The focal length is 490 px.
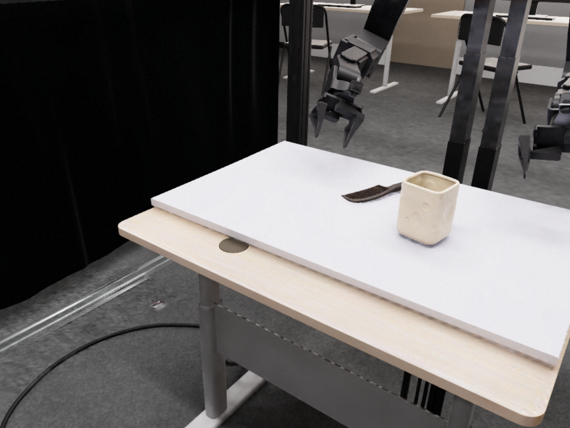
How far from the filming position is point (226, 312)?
1.117 m

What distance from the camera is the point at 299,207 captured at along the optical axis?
1034 mm

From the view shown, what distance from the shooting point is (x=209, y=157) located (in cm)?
225.9

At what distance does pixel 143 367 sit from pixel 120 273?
54.0 cm

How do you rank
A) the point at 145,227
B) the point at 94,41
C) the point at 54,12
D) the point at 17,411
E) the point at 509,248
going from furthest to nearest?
the point at 94,41
the point at 54,12
the point at 17,411
the point at 145,227
the point at 509,248

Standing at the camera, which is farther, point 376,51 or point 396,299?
point 376,51

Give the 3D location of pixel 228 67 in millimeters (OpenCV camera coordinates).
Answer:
(-253, -652, 2177)

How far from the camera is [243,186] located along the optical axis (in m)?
1.126

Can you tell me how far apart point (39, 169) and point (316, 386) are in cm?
111.5

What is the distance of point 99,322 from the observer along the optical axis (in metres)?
1.653

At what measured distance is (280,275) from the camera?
84.4 centimetres

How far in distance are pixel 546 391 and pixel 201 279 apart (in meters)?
0.704

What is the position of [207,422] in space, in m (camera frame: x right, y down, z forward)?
(-0.200, 0.540, 1.275)

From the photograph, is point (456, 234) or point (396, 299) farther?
point (456, 234)

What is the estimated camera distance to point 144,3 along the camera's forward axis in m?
1.784

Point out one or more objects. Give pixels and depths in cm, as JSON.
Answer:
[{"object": "beige square cup", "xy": [423, 213], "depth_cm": 86.9}, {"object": "dark brown comb", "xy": [368, 196], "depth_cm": 107.4}]

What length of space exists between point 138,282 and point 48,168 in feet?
1.766

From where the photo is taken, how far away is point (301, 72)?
2.294 m
